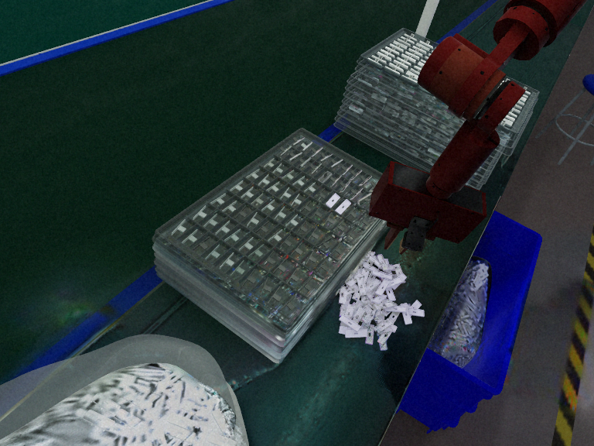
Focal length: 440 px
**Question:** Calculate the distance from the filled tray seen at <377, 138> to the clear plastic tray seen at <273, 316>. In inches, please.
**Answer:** 23.3 in

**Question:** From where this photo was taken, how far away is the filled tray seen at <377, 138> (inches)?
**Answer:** 40.7 in

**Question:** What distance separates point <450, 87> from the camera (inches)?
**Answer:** 17.7 in

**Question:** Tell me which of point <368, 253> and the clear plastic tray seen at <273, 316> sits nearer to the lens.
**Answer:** The clear plastic tray seen at <273, 316>

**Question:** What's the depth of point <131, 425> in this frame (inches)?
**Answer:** 21.7 in

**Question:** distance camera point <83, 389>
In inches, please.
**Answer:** 23.0 in

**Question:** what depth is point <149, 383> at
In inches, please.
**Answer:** 23.5 in

